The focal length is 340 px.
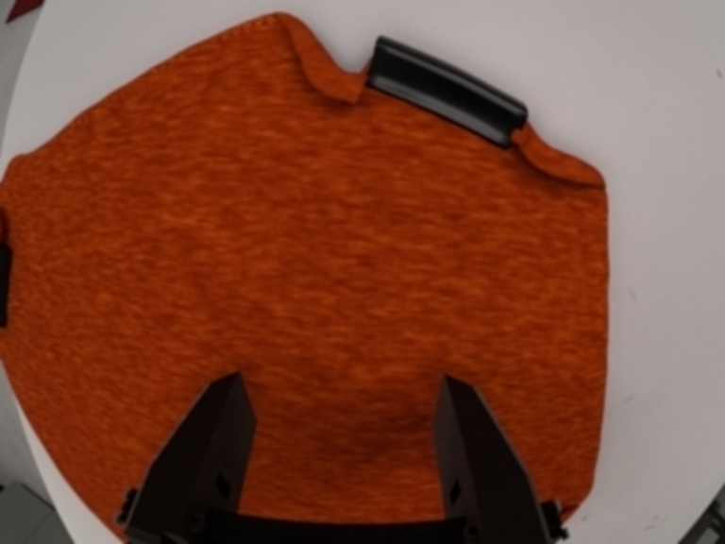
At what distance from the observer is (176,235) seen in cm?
9.9

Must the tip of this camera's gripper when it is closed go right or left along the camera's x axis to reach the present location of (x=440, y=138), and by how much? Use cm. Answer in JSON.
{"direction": "right", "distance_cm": 2.9}

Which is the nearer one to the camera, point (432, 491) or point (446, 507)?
point (446, 507)

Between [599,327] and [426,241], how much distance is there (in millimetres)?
76

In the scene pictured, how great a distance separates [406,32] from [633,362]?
15.7cm

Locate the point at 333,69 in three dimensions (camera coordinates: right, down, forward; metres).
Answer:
(-0.008, -0.057, 0.084)

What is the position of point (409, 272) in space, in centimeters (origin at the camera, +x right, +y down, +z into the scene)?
(1.4, 0.0, 10.1)

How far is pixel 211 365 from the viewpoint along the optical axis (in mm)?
108

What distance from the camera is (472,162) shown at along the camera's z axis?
0.311ft

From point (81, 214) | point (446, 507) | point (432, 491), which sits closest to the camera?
point (446, 507)

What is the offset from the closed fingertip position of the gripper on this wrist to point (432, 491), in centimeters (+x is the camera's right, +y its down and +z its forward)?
(3.5, 5.3, 2.5)

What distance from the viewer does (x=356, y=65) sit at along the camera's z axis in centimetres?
9.2

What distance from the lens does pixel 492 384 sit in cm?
10.9

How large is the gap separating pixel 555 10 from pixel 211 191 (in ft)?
0.452

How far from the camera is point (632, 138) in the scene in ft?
0.308

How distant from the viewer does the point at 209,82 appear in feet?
0.293

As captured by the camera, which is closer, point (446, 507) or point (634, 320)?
point (446, 507)

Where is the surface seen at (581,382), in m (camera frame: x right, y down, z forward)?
(0.086, 0.043, 0.110)

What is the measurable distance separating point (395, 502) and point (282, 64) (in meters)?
0.168

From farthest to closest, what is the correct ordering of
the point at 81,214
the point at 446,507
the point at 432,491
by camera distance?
1. the point at 432,491
2. the point at 81,214
3. the point at 446,507

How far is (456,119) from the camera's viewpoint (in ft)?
0.295

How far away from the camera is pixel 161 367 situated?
108 millimetres

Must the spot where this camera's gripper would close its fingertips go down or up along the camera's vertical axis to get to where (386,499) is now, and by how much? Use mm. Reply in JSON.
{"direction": "down", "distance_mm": 56}

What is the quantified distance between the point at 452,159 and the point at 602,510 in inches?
8.44

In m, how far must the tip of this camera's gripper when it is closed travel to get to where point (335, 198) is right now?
0.059

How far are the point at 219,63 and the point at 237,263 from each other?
0.066 meters
